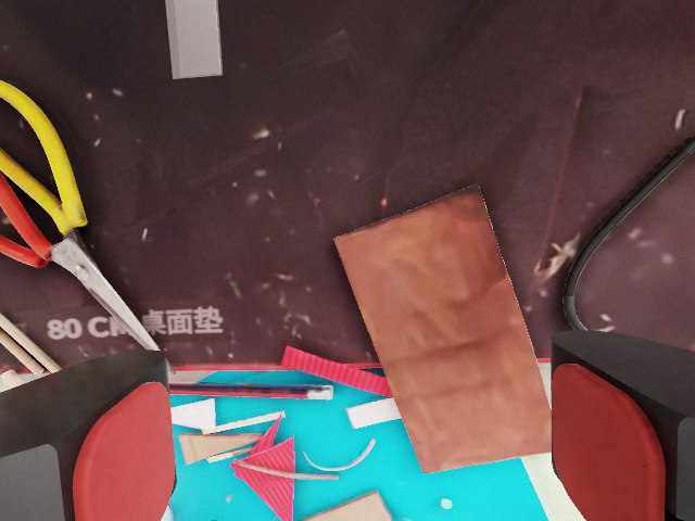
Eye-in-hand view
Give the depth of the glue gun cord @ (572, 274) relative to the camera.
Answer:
13.4 cm
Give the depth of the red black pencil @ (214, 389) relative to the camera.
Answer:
18.7 cm
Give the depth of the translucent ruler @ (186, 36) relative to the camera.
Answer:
14.7 cm
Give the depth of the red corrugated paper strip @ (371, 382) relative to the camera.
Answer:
16.7 cm
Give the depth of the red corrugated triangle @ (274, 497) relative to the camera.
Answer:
19.3 cm
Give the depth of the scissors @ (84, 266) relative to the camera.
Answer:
18.4 cm
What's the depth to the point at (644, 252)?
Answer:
13.1 cm
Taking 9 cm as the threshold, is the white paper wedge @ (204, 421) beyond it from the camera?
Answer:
Yes
